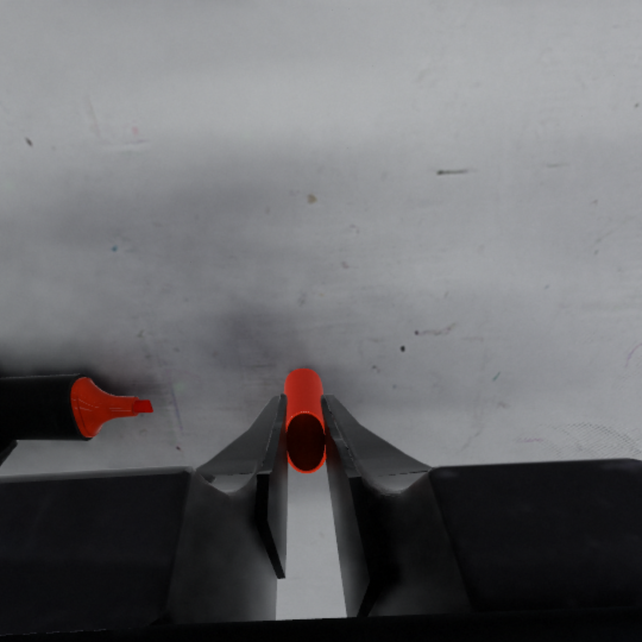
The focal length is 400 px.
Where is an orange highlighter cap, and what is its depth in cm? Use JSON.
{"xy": [306, 411], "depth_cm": 13.1}
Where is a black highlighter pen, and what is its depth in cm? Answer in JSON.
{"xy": [43, 403], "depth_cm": 15.1}
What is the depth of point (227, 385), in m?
0.17
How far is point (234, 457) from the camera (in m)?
0.09
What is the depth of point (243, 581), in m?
0.06
